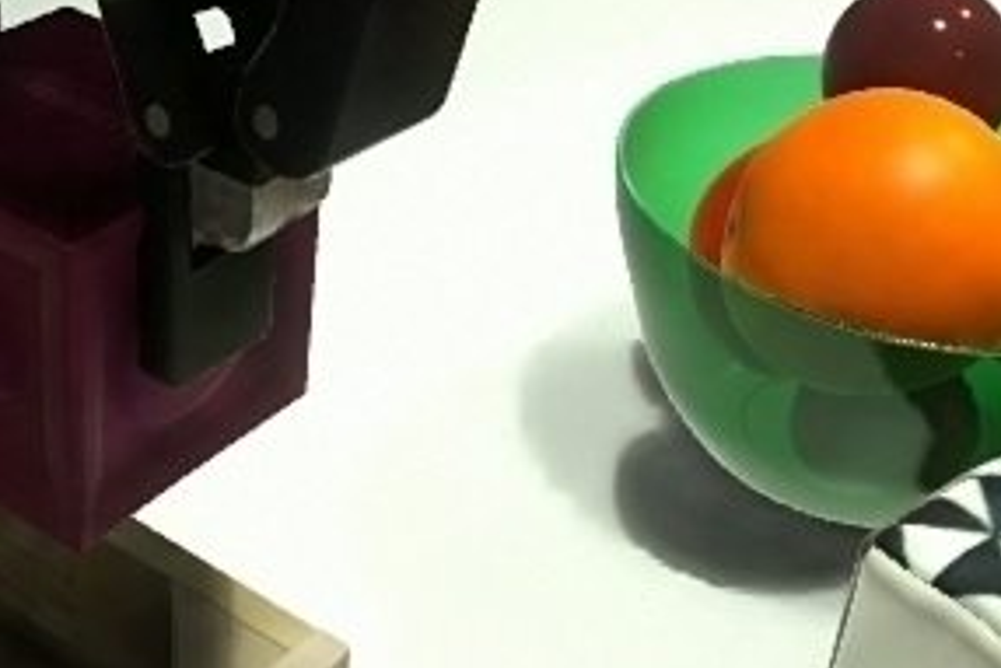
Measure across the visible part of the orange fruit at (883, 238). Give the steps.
Physical size ≈ 5.6 cm
Edges: (858, 328), (925, 94)
Apparent size = √((925 − 858)² + (328 − 94)²) = 243 px
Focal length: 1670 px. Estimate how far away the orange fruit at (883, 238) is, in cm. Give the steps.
Distance = focal length × physical size ÷ apparent size = 1670 × 5.6 ÷ 243 = 38.5 cm
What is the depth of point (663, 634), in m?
0.405
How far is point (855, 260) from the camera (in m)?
0.363
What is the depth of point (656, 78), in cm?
67.0
